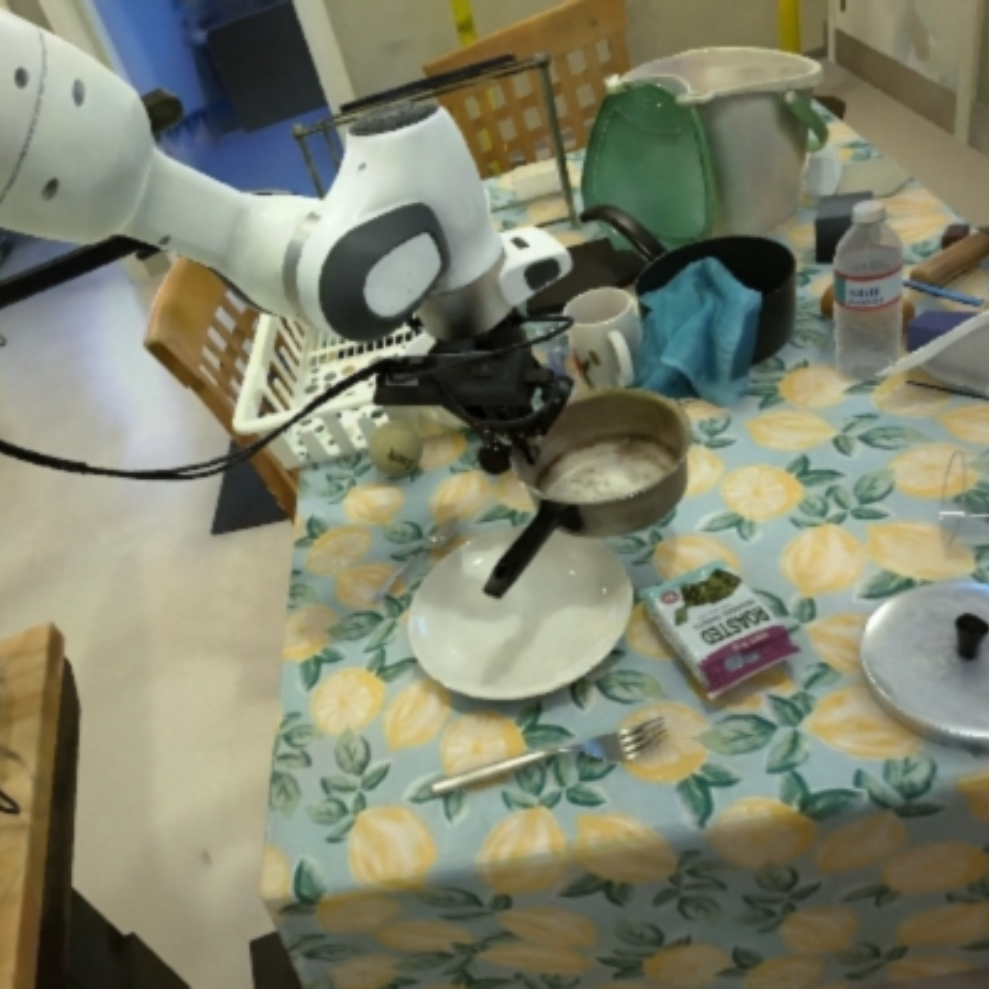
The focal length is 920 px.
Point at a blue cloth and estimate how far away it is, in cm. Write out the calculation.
Location: (688, 325)
Edges: (685, 397), (708, 257)
Size in the image = sqrt((708 - 685)^2 + (397 - 257)^2) = 142 px
Real size: about 16.2 cm
Depth = focal length * real size / size in the image = 920 * 16.2 / 142 = 105.0 cm
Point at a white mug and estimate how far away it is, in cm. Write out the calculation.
Location: (597, 364)
Edges: (571, 344), (637, 333)
Size in the image = sqrt((637 - 571)^2 + (344 - 333)^2) = 67 px
Real size: about 7.9 cm
Depth = focal length * real size / size in the image = 920 * 7.9 / 67 = 108.5 cm
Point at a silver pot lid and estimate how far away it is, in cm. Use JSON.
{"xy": [982, 678], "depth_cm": 69.3}
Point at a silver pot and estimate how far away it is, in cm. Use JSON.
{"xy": [641, 433], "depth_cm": 90.2}
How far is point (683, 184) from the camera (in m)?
1.260
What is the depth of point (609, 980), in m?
0.863
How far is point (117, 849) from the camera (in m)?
1.784
